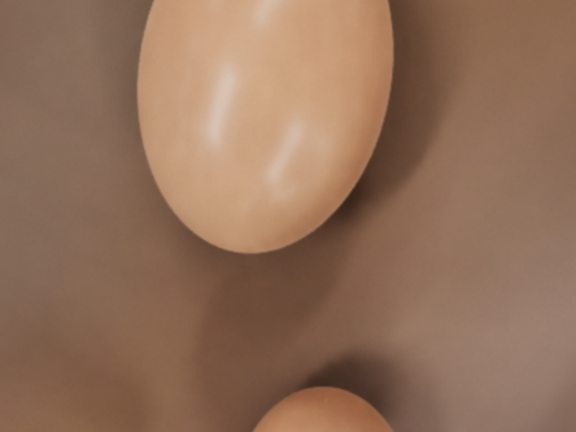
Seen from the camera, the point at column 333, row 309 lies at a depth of 11.3 centimeters.
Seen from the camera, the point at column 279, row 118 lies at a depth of 6.2 centimeters.
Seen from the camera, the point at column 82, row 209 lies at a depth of 11.2 centimeters.
